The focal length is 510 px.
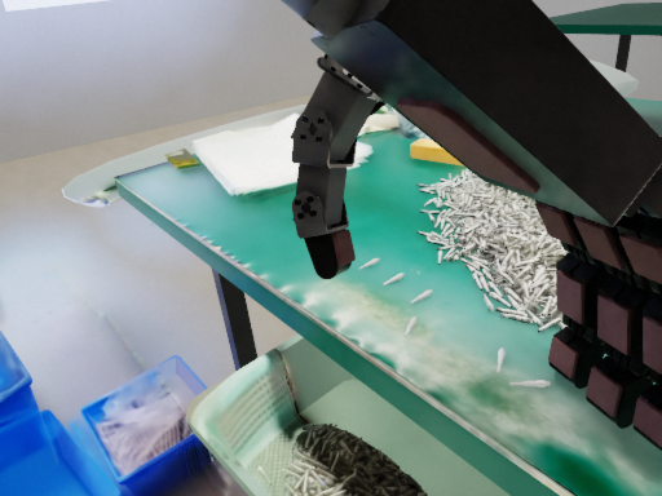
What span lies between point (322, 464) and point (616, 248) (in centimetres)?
33.1

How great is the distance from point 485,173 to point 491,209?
347mm

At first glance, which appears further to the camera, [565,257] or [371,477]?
[371,477]

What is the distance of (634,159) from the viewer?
201 millimetres

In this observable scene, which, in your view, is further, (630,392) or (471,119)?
(630,392)

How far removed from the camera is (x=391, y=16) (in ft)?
0.532

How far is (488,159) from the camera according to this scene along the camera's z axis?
22.7cm

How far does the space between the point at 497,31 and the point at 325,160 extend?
0.440ft

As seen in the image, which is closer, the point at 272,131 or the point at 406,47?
the point at 406,47

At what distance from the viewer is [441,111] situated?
20.6 centimetres

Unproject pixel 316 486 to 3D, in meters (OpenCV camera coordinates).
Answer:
(-0.013, 0.213, 0.459)

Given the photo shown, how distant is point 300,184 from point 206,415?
11.09 inches

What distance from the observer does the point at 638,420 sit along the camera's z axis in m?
0.287

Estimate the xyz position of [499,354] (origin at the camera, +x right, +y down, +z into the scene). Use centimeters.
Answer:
(12.5, 7.9, 38.0)

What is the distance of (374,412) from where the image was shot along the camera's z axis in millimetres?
544

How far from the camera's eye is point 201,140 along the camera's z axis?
983 mm

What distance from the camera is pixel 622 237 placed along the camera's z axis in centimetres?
24.9
